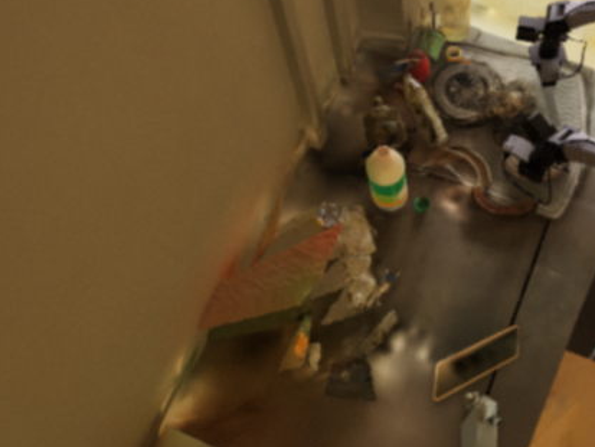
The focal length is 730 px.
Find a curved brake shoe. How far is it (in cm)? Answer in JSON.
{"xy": [451, 150], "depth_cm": 203.3}
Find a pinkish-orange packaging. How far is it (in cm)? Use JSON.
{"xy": [297, 274], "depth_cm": 170.8}
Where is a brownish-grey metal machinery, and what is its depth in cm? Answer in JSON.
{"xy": [379, 118], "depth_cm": 198.4}
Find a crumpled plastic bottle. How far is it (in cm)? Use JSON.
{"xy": [424, 108], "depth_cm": 203.8}
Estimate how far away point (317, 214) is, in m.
1.826
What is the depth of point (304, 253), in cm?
173.4
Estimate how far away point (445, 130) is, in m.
2.093
